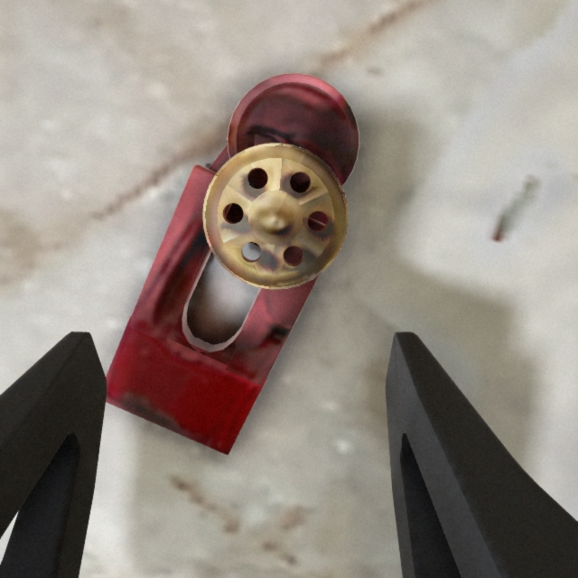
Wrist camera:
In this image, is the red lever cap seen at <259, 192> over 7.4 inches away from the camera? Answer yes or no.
No.
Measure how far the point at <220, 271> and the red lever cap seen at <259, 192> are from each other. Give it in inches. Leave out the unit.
1.5
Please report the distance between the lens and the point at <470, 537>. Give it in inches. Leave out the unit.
2.3
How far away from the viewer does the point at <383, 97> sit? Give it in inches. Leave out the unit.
5.8
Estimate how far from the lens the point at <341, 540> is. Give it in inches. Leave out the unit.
6.5
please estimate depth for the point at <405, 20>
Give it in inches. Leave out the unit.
5.7
